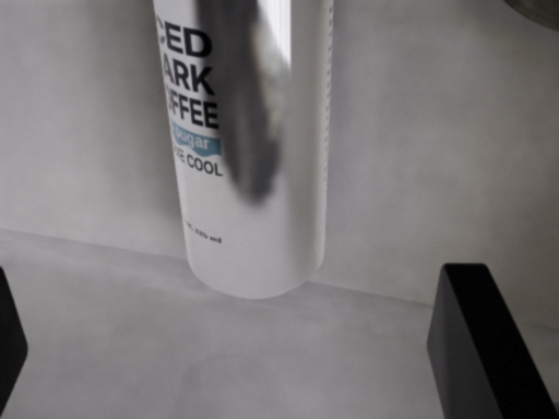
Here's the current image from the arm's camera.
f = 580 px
Along the approach direction, how far is the coffee can located at [224, 62] past the fingertips?
(A) 0.6 inches (B) 1.1 inches (C) 3.1 inches (D) 1.8 inches
Answer: C
Side offset from my fingertips to the surface at [99, 298]?
(A) 3.0 inches to the left (B) 3.0 inches to the right
Answer: A
Is the surface at [500, 172] left or right of the robot hand?
(A) right (B) left
Answer: A
Teleop check — nudging the hand 10 inches forward, would it still be short of the surface at [500, 172]?
(A) Yes (B) No
Answer: B
Quick check: fingertips to the surface at [330, 184], along the approach axis, how far?
(A) 9.5 inches (B) 2.9 inches (C) 1.6 inches (D) 5.3 inches
Answer: D
The surface at [330, 184]: left or right of the hand?
(A) left (B) right
Answer: B
